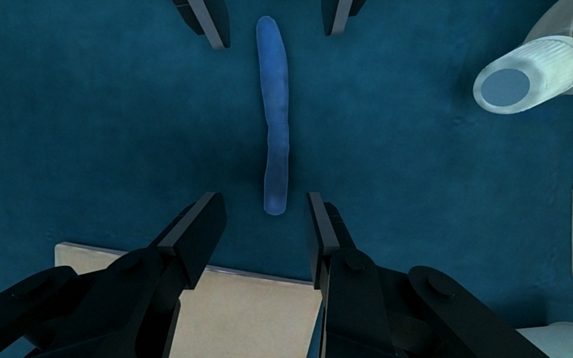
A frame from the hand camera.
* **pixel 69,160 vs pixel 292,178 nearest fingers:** pixel 292,178
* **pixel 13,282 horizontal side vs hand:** left
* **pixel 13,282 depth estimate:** 13.9 cm
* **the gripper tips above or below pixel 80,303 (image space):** above
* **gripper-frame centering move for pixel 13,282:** left 21.6 cm, down 8.5 cm
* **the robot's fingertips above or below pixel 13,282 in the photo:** above
